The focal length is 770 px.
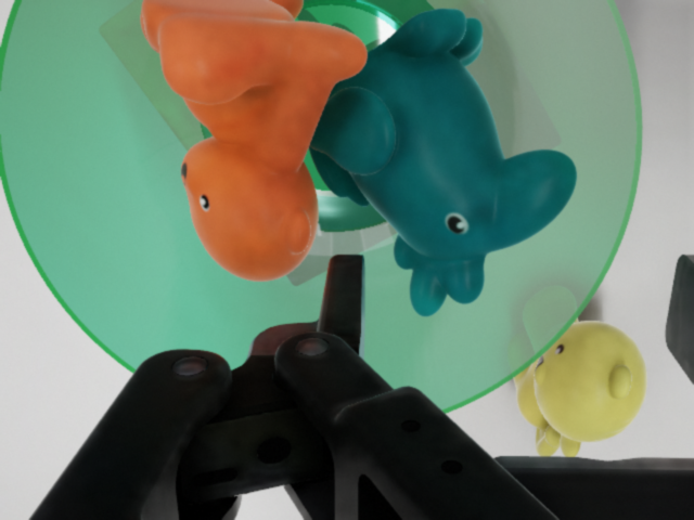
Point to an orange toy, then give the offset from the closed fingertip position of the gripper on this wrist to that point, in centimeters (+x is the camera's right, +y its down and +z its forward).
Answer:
(241, 193), offset (-6.5, -2.3, 3.9)

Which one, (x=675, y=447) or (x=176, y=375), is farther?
(x=675, y=447)

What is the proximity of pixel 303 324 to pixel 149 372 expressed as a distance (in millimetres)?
32

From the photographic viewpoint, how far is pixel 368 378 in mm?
110

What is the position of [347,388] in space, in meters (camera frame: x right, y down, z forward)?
(0.000, 0.018, 0.108)

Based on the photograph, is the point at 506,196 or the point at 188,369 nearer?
the point at 188,369

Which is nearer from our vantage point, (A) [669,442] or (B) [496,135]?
(B) [496,135]

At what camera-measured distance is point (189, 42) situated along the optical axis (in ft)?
0.584

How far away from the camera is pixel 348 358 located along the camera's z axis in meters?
0.115

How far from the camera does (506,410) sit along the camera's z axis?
0.372 meters

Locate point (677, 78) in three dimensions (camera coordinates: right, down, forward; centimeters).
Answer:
(13.0, -7.1, 30.3)

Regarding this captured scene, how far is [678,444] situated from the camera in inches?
14.83

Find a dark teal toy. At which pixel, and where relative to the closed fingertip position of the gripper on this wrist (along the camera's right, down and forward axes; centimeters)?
[408, 135], offset (-2.0, -3.8, 3.5)

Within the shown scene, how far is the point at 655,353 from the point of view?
0.356 m

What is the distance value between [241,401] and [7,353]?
295 mm

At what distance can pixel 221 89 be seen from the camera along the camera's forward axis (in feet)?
0.597

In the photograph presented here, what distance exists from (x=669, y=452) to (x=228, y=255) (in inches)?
10.58

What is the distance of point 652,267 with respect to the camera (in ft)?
1.108

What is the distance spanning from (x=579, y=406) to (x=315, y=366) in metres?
0.189
